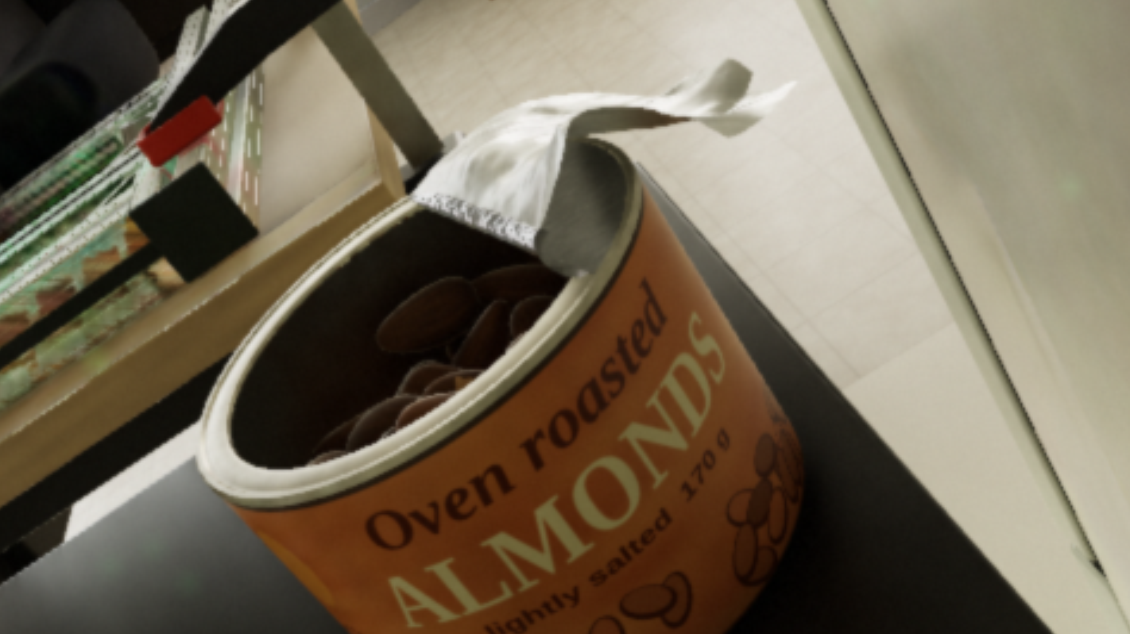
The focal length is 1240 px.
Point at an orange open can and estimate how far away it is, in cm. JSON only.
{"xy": [580, 437], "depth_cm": 17.1}
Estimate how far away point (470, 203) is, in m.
0.22
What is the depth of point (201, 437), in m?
0.21
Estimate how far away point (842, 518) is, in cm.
19.7
